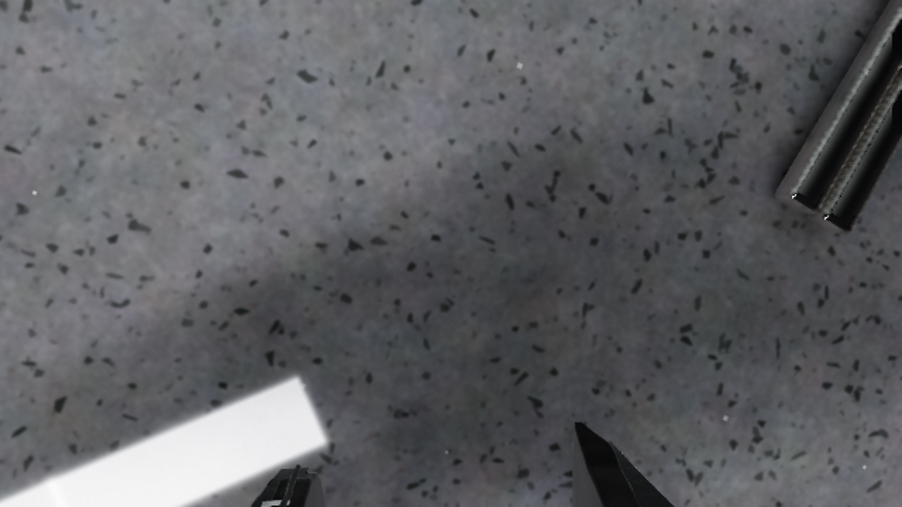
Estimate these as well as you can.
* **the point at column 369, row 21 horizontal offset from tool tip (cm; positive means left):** 1.2
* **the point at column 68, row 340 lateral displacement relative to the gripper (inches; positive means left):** 2.5
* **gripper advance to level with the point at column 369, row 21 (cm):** 4.7
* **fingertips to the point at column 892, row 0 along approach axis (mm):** 55
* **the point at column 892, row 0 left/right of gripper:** right
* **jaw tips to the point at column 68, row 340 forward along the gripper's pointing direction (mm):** 28
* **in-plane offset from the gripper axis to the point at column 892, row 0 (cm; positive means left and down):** [-8.4, -6.8]
